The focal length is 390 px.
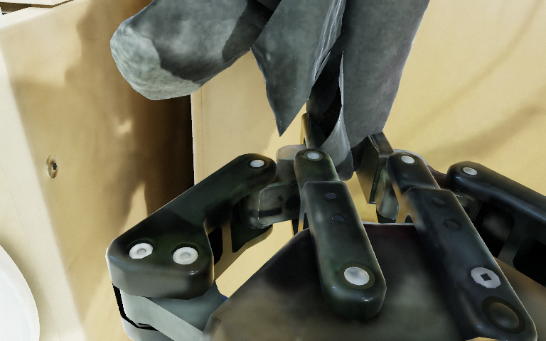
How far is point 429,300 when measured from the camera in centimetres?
7.9

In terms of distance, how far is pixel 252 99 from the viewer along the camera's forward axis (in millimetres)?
233

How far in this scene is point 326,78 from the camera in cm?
13.8

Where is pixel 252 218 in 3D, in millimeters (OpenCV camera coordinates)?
(-7, 16, 126)

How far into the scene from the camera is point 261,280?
3.25 inches

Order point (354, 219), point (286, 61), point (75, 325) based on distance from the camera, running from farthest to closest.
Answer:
point (75, 325), point (286, 61), point (354, 219)

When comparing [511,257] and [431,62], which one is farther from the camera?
[431,62]

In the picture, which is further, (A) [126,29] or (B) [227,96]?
(B) [227,96]

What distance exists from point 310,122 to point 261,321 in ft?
0.309

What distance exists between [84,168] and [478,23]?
426mm

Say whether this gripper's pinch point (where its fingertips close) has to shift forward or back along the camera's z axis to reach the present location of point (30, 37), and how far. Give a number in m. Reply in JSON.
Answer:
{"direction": "forward", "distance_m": 0.031}

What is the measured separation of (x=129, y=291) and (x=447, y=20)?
0.455 m

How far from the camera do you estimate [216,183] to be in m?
0.109

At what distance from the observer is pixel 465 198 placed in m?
0.121

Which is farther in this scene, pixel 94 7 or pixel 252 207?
pixel 94 7

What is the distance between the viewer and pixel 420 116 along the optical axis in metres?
0.494

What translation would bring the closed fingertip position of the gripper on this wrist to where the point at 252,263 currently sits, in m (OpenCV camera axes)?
(-0.043, 0.090, 0.134)

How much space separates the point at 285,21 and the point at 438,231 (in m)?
0.068

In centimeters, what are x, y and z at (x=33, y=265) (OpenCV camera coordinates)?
(-15.5, 6.2, 25.3)

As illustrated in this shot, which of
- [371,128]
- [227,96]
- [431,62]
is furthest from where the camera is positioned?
[431,62]

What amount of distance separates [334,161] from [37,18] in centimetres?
18.2

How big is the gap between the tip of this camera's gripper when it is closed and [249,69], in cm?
7.8

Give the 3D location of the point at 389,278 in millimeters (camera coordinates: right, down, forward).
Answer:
(25, 23, 84)

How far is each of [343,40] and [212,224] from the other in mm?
76

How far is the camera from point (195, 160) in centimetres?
26.3

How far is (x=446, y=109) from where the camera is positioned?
0.489m

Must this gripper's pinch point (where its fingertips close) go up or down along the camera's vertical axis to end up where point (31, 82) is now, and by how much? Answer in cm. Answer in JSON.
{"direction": "up", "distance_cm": 3.1}
